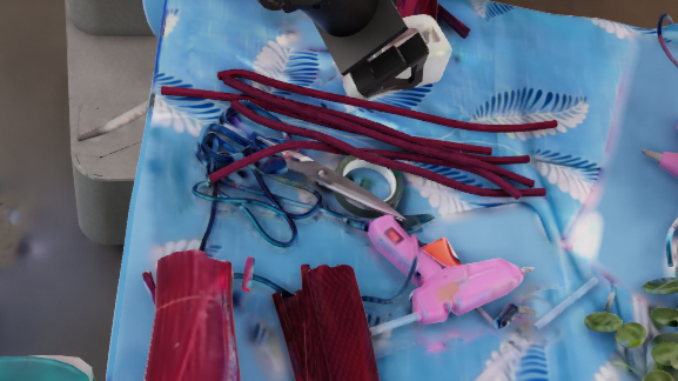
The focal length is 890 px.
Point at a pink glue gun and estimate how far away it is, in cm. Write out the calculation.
Position in the image: (489, 279)
Opposite edges: (428, 244), (458, 315)
Apparent span = sqrt((458 - 428)^2 + (315 - 244)^2) = 77 px
Real span ≈ 6.6 cm
Depth = focal length * real span / apparent span = 890 * 6.6 / 77 = 76.3 cm
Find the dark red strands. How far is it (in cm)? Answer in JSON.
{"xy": [481, 172], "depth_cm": 81.0}
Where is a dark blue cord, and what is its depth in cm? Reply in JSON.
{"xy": [209, 167], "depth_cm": 75.7}
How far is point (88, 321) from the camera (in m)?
1.455
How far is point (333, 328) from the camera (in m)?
0.693
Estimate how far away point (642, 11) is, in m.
2.068
